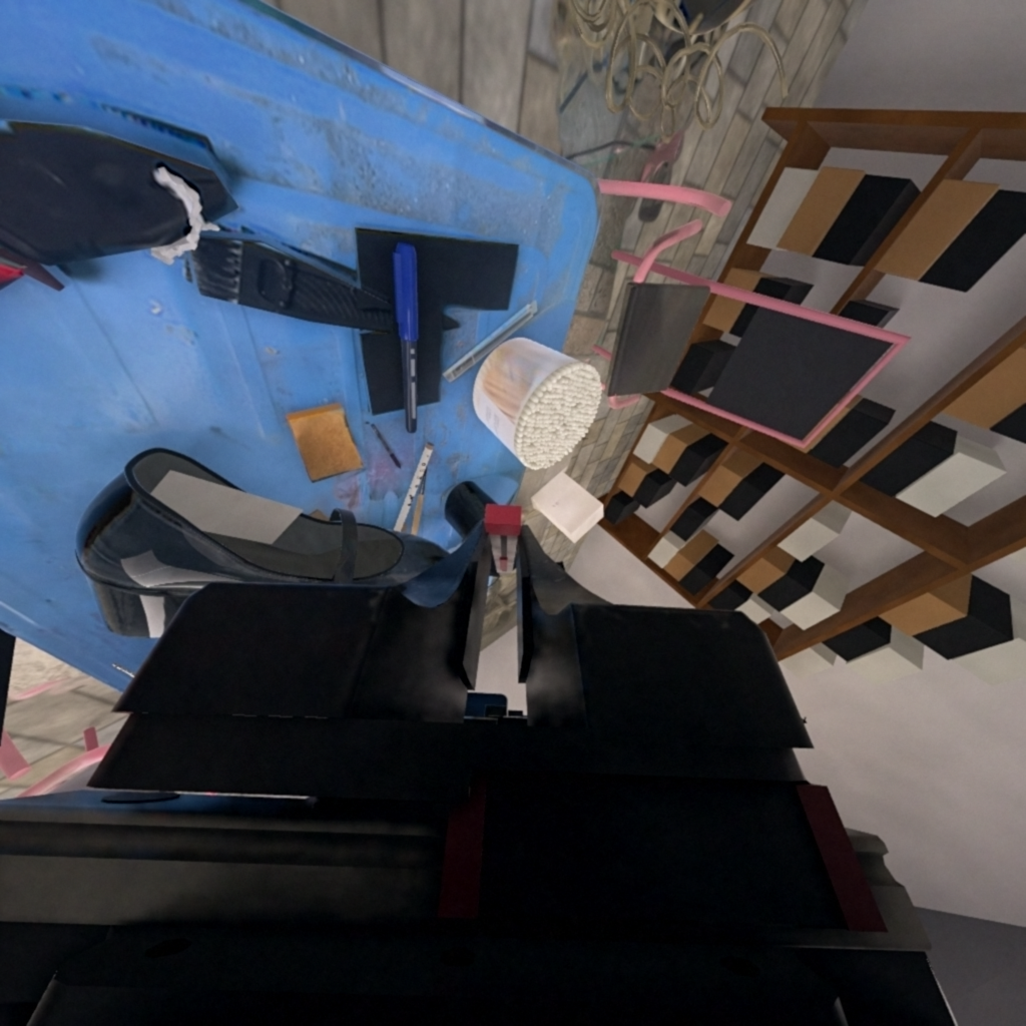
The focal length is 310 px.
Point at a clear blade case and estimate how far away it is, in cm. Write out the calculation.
Location: (524, 313)
Endpoints: (447, 378), (532, 308)
Size in the image = √((532 - 447)² + (378 - 308)²) = 110 px
True size ≈ 9.7 cm
Depth = focal length × true size / size in the image = 310 × 9.7 / 110 = 27.3 cm
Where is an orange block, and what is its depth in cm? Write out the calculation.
Location: (315, 445)
Endpoints: (313, 408), (336, 474)
Size in the image = √((336 - 313)² + (474 - 408)²) = 70 px
True size ≈ 5.4 cm
Depth = focal length × true size / size in the image = 310 × 5.4 / 70 = 23.9 cm
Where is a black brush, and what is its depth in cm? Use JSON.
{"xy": [304, 283], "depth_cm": 16.8}
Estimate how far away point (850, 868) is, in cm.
2.3
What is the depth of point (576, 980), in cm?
2.0
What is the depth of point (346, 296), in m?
0.18
